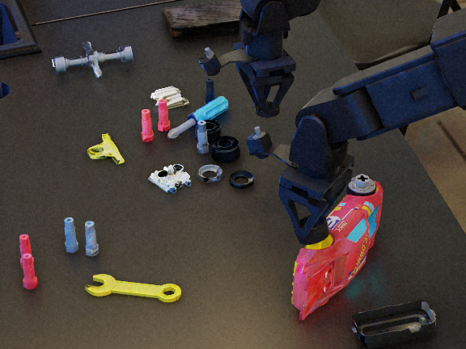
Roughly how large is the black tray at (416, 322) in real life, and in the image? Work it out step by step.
Actual size ≈ 11.7 cm
Edges: (353, 332), (435, 315)
Apparent size = √((435 − 353)² + (332 − 315)²) = 84 px
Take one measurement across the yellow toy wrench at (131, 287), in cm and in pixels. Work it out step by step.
Actual size ≈ 11.4 cm
Edges: (102, 285), (181, 291)
Apparent size = √((181 − 102)² + (291 − 285)²) = 79 px
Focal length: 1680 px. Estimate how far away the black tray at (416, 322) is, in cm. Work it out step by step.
Depth = focal length × actual size ÷ apparent size = 1680 × 11.7 ÷ 84 = 234.0 cm
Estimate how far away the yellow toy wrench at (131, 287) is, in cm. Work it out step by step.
Depth = focal length × actual size ÷ apparent size = 1680 × 11.4 ÷ 79 = 242.4 cm
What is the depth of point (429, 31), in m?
3.673
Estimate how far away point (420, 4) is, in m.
3.780
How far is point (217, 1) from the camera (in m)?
3.097
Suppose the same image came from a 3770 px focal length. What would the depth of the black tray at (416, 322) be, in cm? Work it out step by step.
Depth = focal length × actual size ÷ apparent size = 3770 × 11.7 ÷ 84 = 525.1 cm
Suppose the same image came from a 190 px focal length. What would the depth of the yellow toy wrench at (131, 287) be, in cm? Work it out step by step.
Depth = focal length × actual size ÷ apparent size = 190 × 11.4 ÷ 79 = 27.4 cm
